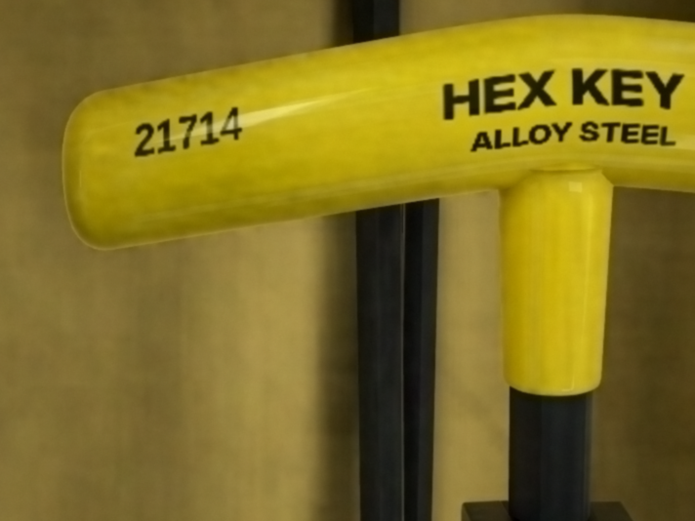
Pixel (x=298, y=2) has a depth from the camera of 25 cm.
Pixel (x=126, y=347) has a depth from the camera of 27 cm.
Pixel (x=540, y=332) has a depth from the camera of 14 cm.
Pixel (x=295, y=28) has a depth from the camera of 25 cm.
Pixel (x=15, y=87) has a depth from the camera of 25 cm.
